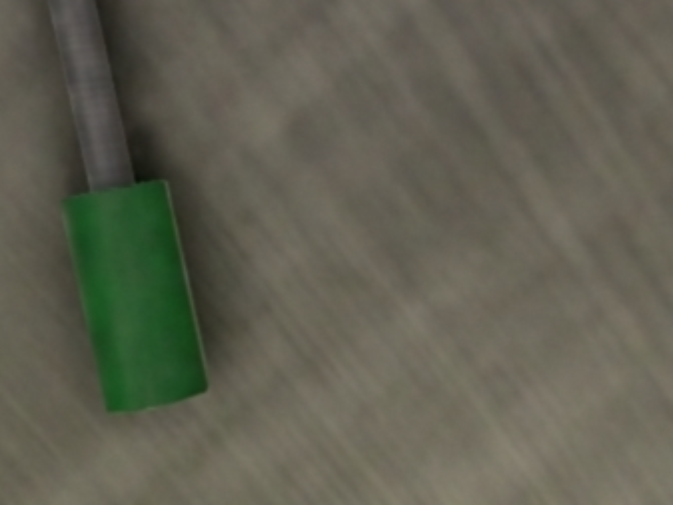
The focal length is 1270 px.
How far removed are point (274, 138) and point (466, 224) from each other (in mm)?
31

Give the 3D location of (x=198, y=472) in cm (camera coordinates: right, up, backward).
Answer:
(-2.0, -3.3, -19.1)

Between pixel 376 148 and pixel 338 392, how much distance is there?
0.121ft

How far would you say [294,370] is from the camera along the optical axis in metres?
0.189

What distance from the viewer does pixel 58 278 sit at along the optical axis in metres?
0.186

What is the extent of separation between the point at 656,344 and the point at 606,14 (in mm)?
50

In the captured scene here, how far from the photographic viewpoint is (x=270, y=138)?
18.4cm

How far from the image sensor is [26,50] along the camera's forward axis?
0.181 metres

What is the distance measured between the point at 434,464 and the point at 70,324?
58 mm

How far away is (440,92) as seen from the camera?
0.184 metres

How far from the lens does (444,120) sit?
0.185m

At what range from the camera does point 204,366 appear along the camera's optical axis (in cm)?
17.9

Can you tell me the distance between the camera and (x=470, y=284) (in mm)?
188

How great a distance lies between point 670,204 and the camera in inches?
7.38

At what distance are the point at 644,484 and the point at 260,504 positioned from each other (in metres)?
0.059

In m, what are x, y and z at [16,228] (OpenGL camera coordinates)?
(-0.045, 0.003, -0.185)

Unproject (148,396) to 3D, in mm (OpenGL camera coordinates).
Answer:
(-25, -19, -172)

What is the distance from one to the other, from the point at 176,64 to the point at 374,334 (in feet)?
0.159
